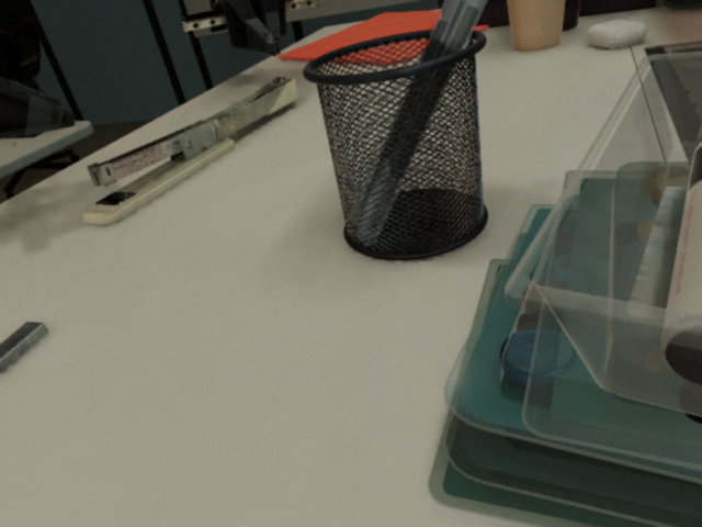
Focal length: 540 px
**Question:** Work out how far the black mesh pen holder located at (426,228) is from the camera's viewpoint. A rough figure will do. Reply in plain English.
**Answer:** 31 cm from the camera.

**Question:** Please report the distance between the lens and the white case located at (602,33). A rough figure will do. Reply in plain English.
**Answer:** 57 cm or so.

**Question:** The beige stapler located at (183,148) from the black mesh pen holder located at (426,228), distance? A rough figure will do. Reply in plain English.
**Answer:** Around 27 cm.

